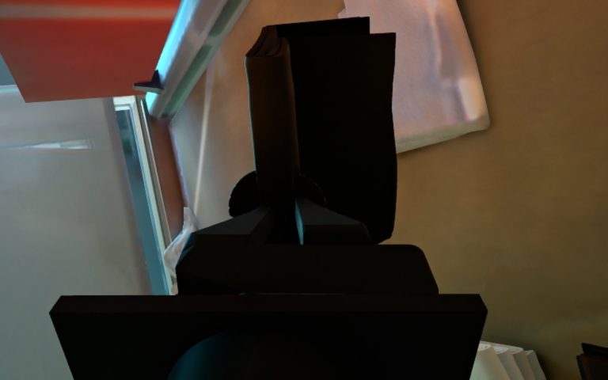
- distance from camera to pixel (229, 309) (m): 0.101
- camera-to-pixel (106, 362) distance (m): 0.109
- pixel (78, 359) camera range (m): 0.108
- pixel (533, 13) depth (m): 0.293
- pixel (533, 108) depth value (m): 0.305
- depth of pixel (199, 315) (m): 0.101
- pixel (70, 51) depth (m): 0.877
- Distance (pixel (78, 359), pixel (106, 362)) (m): 0.007
